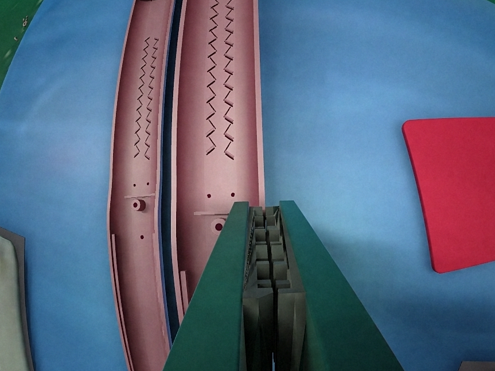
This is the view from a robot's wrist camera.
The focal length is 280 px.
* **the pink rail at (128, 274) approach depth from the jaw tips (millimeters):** 38
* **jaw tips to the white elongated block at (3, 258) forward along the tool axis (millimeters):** 47
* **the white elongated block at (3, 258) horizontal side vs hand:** left
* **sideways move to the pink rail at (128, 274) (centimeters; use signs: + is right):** -6.5
